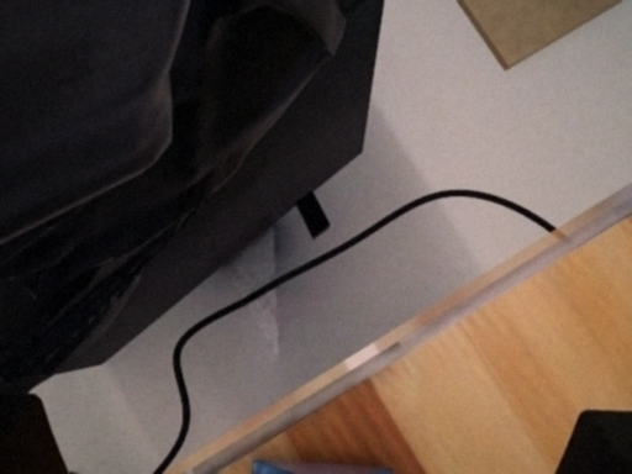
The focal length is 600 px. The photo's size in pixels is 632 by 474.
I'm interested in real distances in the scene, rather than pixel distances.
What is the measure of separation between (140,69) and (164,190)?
4.60 inches

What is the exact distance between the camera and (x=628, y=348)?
0.173 metres

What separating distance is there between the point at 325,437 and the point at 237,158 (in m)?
0.150

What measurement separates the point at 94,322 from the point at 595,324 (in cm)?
27.7

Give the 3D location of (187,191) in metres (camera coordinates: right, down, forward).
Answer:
(-0.055, -0.019, 0.257)

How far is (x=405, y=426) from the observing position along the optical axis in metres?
0.171

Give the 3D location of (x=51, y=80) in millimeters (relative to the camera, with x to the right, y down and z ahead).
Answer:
(-47, -28, 107)

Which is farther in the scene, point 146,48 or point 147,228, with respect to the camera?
point 147,228

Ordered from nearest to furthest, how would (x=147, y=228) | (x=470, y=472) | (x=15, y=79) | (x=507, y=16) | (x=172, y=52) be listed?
(x=15, y=79), (x=172, y=52), (x=470, y=472), (x=147, y=228), (x=507, y=16)

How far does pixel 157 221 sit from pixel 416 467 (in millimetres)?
141

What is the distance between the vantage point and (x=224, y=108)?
0.219m

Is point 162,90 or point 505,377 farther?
point 505,377

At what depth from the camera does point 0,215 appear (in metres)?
0.123

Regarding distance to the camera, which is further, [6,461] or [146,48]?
[146,48]

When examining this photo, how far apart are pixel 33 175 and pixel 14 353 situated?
6.47 inches

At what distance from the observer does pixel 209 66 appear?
0.185 m

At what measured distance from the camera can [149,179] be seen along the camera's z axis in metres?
0.212

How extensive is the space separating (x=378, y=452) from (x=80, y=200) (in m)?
0.105

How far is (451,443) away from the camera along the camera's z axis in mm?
170

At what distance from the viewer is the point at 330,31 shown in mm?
286

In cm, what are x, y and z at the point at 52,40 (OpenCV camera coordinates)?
(-4.7, -3.5, 10.7)

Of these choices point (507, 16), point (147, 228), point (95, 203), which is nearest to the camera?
point (95, 203)

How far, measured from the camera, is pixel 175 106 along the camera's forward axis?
18.6 cm
